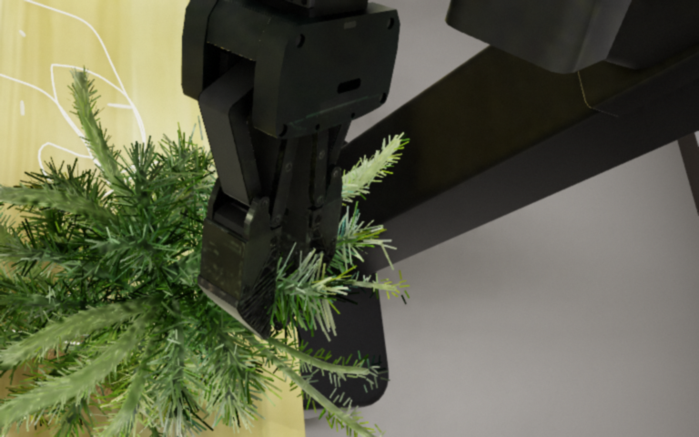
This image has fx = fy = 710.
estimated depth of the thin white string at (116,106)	30.5 inches.
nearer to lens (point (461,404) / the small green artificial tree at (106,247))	The small green artificial tree at (106,247).
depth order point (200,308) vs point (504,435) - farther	Point (504,435).
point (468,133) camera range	34.2 inches.
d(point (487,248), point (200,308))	74.2 inches.
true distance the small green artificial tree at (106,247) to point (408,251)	31.8 inches.
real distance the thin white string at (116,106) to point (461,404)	56.7 inches.
